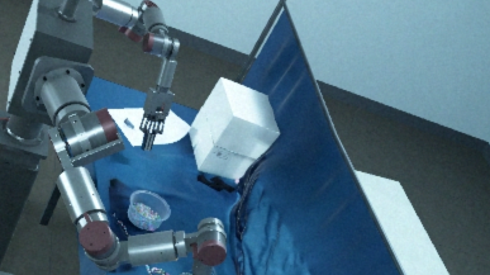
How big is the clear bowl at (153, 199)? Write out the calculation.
True size ~ 13.7 cm
Edges: (131, 195), (160, 224)
Size in the image = sqrt((160 - 131)**2 + (224 - 195)**2) = 41 px
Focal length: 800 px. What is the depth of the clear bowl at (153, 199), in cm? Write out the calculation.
Depth = focal length * true size / size in the image = 800 * 13.7 / 41 = 267.3 cm
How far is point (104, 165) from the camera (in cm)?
272.8
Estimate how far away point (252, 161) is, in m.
2.93
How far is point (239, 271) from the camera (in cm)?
257.7
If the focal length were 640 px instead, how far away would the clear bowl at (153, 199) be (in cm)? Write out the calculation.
Depth = focal length * true size / size in the image = 640 * 13.7 / 41 = 213.9 cm
